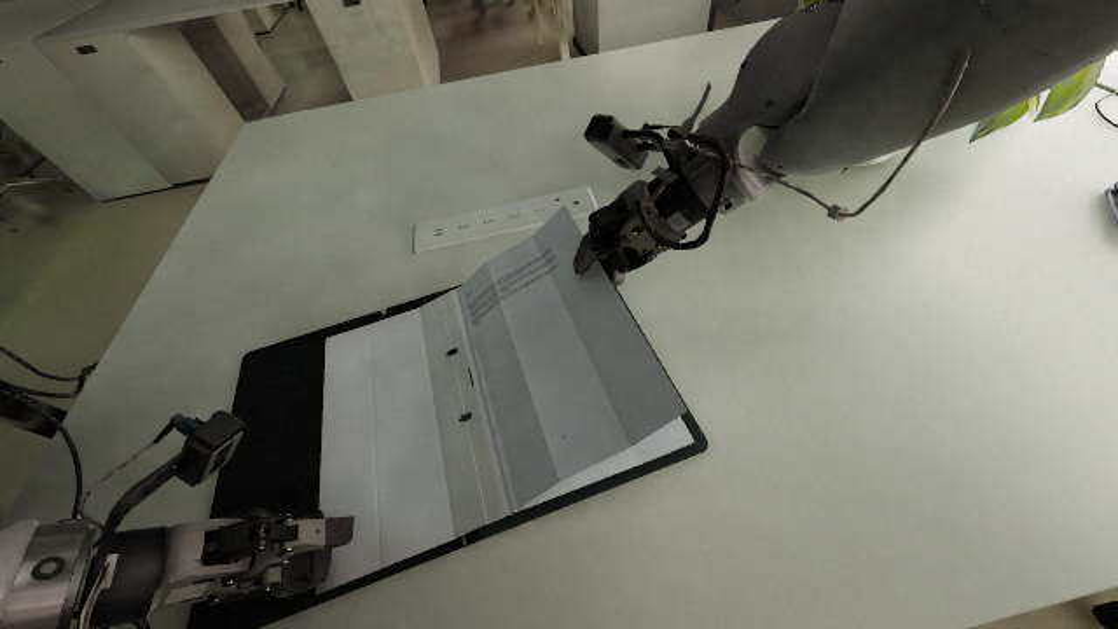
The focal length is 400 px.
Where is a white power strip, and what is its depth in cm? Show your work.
Location: (577, 198)
Opposite edges: (412, 239), (593, 199)
Apparent size = sqrt((593 - 412)^2 + (239 - 199)^2) = 185 px
Physical size ≈ 29.8 cm
Depth = focal length * physical size / apparent size = 400 * 29.8 / 185 = 64.4 cm
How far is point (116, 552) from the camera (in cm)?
25.9
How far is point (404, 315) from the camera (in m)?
0.54
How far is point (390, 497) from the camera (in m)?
0.40
